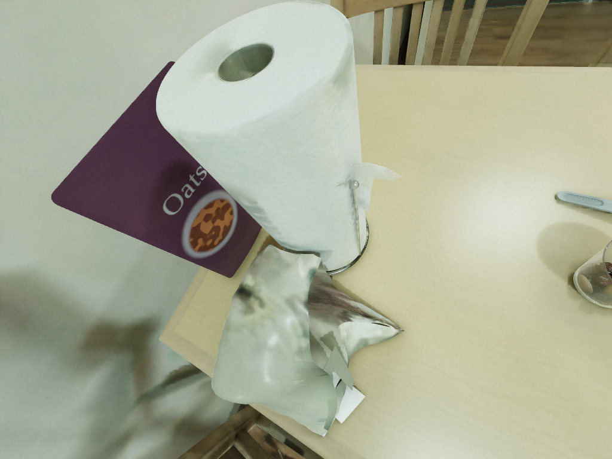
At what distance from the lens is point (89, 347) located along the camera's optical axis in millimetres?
371

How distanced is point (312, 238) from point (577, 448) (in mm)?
352

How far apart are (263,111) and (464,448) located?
0.393 meters

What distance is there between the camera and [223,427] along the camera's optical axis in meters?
0.486

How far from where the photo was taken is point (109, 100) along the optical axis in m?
0.302

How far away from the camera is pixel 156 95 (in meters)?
0.224

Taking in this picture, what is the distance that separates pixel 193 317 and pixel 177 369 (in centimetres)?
29.3

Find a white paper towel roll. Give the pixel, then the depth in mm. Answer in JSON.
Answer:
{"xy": [271, 167], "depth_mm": 146}

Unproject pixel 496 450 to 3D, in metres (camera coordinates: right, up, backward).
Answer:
(0.209, -0.243, -0.247)

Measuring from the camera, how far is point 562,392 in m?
0.254

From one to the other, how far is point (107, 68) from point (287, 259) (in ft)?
1.115

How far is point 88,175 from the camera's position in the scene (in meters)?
0.194

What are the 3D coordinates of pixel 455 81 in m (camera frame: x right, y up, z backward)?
(0.320, 0.316, -0.481)

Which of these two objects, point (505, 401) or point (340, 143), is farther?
point (505, 401)

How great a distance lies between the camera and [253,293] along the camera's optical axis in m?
0.258

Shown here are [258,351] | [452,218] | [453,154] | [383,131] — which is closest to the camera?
[258,351]

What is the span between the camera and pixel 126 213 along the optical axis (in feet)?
0.742

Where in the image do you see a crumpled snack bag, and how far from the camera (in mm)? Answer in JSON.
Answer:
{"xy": [282, 302], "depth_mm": 250}

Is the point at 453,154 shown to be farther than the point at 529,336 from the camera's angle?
Yes
